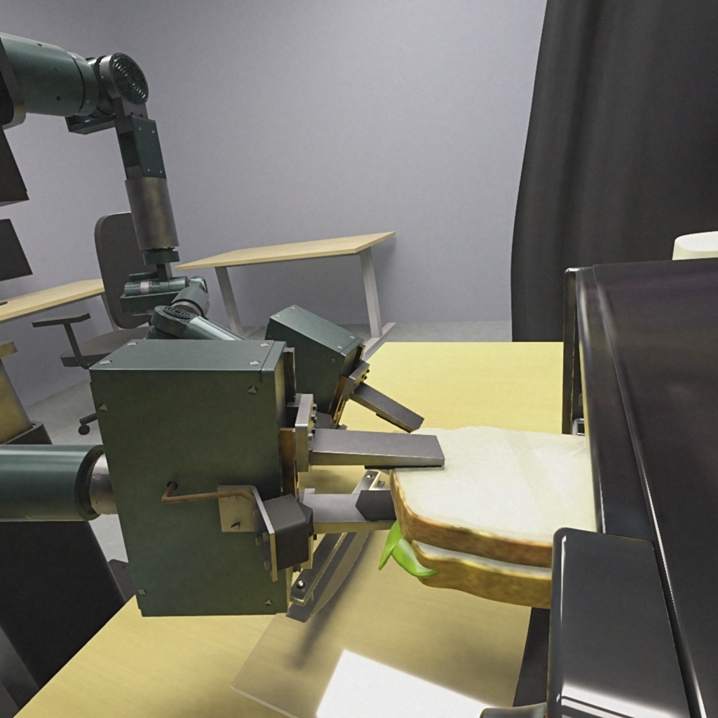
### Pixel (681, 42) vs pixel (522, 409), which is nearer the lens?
pixel (522, 409)

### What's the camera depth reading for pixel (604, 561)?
approx. 9.4 cm

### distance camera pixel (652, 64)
approx. 81.2 cm

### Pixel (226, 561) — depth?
approx. 23.2 cm

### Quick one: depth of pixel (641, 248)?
approx. 90.7 cm

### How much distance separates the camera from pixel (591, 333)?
approx. 21.4 cm

